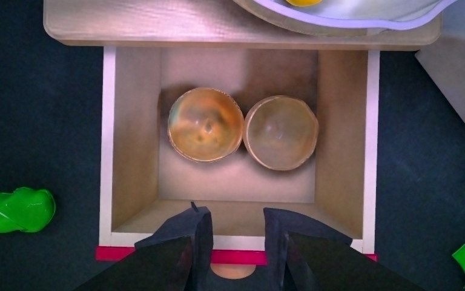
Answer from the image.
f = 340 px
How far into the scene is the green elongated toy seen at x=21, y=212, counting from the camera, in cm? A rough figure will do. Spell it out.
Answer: Twenty-one centimetres
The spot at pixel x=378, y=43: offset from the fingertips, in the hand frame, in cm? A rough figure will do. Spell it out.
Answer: Right by five centimetres, then up by six centimetres, then forward by three centimetres
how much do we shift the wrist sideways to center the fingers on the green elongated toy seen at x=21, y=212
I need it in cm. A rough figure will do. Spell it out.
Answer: Left by thirteen centimetres
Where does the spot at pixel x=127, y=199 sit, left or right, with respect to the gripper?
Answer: Left
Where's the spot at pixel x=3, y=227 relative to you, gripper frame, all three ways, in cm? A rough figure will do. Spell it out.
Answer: Left by fourteen centimetres, then down by five centimetres, then forward by eight centimetres
